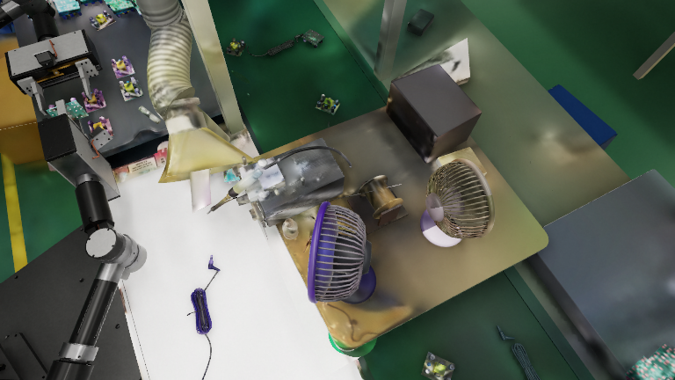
I'd like the distance from the camera to the soldering station at (287, 185).
Answer:
~708 millimetres
If you stretched a string from the spool at (381, 203) straight to the beige fume duct at (170, 82), how long would it be?
Answer:
~422 millimetres
Say the depth of the purple fan at (343, 253).
Answer:
~555 millimetres
How far off is the dark box at (415, 105) from whoever took this picture?
Answer:
~770 millimetres
